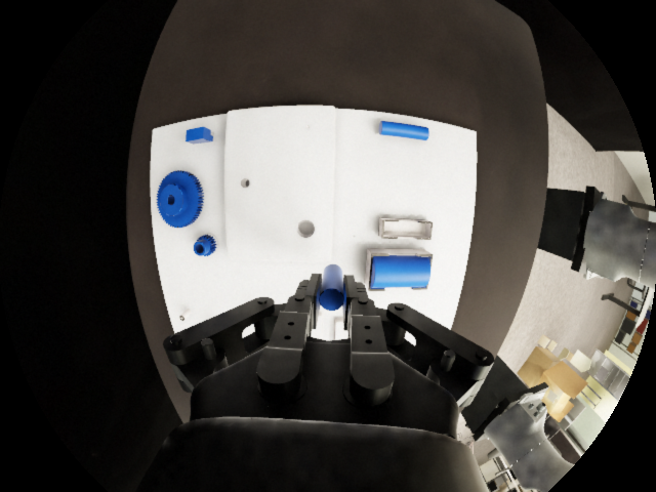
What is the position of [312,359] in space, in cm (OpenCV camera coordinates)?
(-0.5, 3.9, 7.2)

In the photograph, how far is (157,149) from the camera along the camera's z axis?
197 mm

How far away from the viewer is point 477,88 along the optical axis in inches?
7.61

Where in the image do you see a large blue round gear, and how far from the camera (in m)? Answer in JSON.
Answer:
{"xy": [172, 206], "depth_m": 0.195}

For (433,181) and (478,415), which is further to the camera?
(478,415)

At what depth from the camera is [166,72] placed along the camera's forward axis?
177mm

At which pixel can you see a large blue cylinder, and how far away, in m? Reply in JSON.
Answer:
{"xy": [410, 267], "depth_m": 0.206}

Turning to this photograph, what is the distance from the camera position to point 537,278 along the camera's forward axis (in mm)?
1134

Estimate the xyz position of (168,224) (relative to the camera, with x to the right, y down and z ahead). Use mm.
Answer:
(-178, -23, 210)

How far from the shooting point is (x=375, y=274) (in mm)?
204

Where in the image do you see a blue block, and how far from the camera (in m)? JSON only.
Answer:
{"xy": [191, 136], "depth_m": 0.174}

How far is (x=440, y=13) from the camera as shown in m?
0.163

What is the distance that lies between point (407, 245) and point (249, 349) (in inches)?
7.42

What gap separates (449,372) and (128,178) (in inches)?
14.40

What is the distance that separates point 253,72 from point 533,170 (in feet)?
1.265

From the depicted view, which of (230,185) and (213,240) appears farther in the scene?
(213,240)

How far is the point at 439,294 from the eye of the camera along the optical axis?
248mm

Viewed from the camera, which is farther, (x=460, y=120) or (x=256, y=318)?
(x=460, y=120)

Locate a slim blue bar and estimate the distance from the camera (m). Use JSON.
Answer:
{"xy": [407, 133], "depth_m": 0.192}

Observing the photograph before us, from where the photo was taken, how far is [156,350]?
27.2 centimetres

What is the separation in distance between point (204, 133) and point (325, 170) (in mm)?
124
